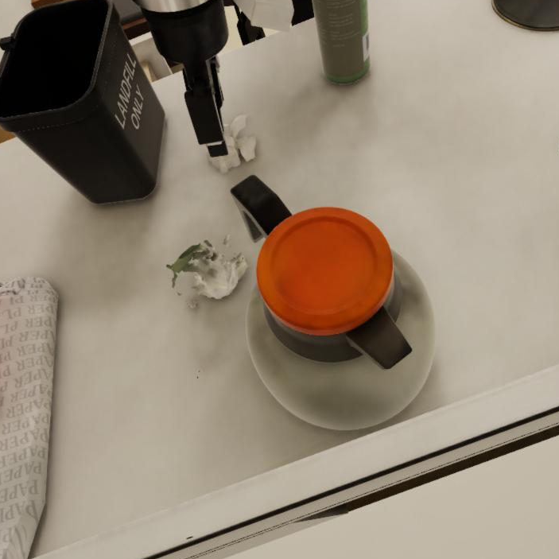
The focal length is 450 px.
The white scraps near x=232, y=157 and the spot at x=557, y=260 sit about 39.2cm from each other.
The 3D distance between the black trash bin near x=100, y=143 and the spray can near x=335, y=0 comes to 31.0cm.
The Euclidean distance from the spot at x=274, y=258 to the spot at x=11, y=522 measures 35.1cm.
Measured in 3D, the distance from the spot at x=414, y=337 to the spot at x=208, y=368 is 23.1cm.
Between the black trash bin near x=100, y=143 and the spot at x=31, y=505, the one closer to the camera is the spot at x=31, y=505.
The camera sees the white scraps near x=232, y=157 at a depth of 58.7cm.
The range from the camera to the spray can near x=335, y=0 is 51.2cm.
